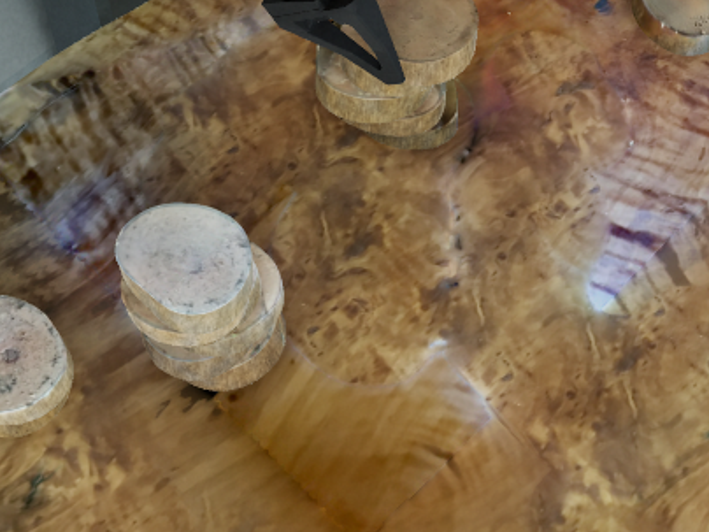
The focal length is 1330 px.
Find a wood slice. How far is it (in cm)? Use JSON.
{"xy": [183, 255], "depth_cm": 71.3}
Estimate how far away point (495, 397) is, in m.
0.82
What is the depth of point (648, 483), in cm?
80.8
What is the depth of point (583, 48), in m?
0.94
